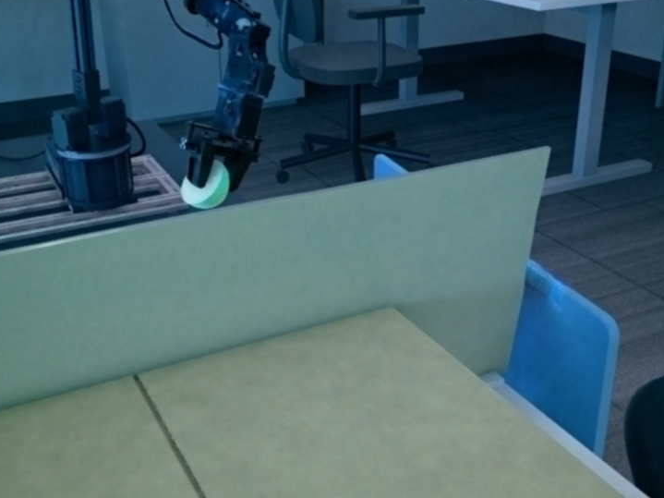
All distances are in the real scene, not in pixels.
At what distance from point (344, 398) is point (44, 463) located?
0.229 meters

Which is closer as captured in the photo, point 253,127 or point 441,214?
point 441,214

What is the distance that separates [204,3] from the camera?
91.7cm

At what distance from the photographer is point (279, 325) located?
30.27 inches

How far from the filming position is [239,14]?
89.4cm

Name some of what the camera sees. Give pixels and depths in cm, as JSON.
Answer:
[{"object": "pale green panel", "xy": [259, 272], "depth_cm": 72.7}]

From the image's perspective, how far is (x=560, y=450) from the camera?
62.0cm

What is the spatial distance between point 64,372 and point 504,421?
1.142 feet

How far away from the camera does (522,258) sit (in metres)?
0.876

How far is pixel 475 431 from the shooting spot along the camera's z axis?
64.1cm

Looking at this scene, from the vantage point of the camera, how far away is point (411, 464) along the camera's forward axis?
1.996ft

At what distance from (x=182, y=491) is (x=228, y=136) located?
0.437 meters

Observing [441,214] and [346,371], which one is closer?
[346,371]

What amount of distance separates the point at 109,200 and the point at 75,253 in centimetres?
51.1

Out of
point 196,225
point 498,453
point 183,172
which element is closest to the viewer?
point 498,453

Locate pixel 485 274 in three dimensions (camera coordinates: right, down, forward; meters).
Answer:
(0.153, 0.026, 0.862)

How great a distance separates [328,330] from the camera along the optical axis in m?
0.780

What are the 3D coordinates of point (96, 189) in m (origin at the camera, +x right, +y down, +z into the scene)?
(-0.307, -0.077, 1.121)
